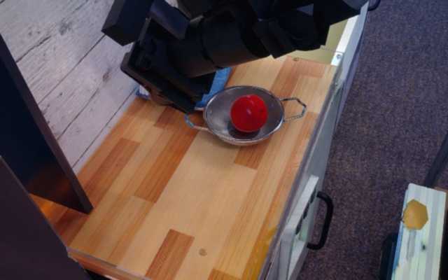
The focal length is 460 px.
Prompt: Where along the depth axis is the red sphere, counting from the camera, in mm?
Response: 535 millimeters.

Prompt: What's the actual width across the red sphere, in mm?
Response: 44 millimeters.

